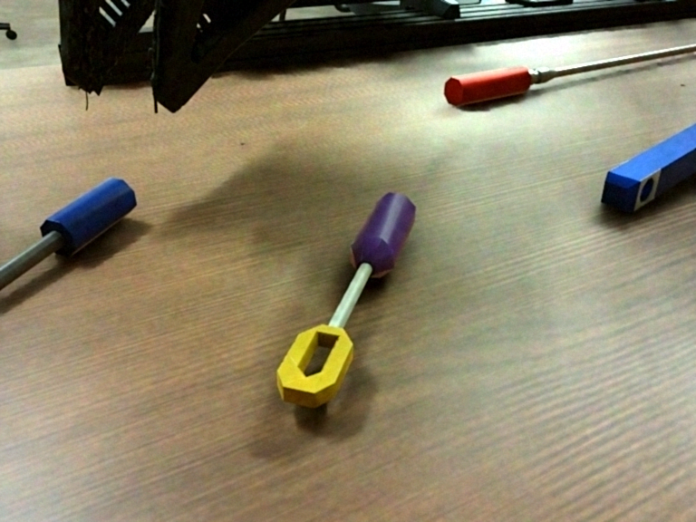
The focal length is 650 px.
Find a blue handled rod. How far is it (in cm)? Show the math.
Position in the image: (96, 218)
Opposite edges: (49, 216), (75, 252)
Size in the image = sqrt((75 - 49)^2 + (252 - 216)^2) = 44 px
True size ≈ 1.5 cm
Depth = focal length * true size / size in the image = 650 * 1.5 / 44 = 22.2 cm
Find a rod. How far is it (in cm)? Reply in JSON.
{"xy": [477, 92], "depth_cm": 38.4}
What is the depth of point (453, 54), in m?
0.51
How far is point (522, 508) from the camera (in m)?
0.14
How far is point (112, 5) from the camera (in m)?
0.26
